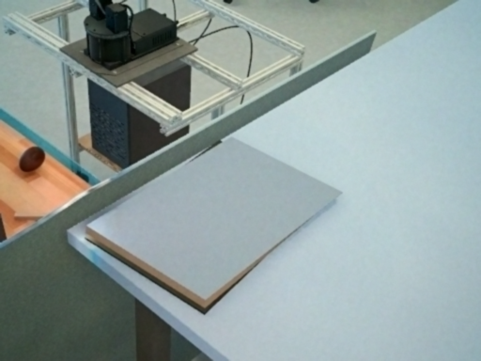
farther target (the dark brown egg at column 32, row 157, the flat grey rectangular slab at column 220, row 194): the dark brown egg
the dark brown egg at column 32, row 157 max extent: 0.2 feet
